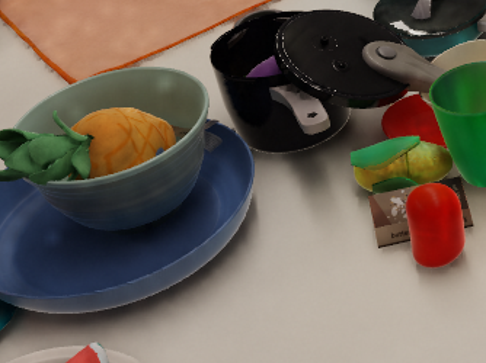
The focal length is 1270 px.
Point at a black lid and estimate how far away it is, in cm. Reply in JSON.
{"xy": [355, 73], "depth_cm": 105.1}
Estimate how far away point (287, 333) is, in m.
0.93
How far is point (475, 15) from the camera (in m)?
1.19
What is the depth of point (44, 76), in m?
1.31
